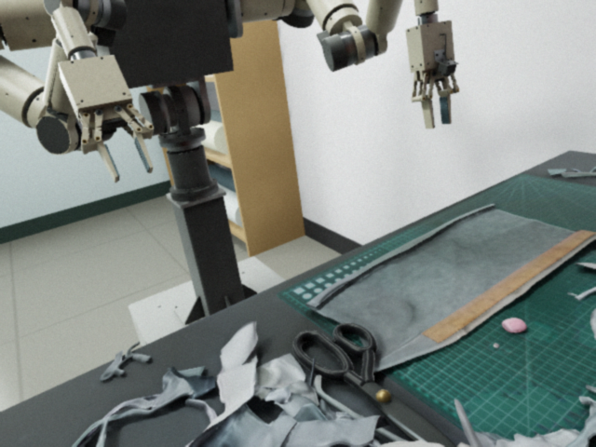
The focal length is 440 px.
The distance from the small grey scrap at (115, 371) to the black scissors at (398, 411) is 31.1 centimeters.
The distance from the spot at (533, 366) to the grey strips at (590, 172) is 58.7 centimeters.
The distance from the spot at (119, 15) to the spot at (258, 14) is 45.9 centimeters.
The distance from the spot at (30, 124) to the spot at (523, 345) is 94.1 centimeters.
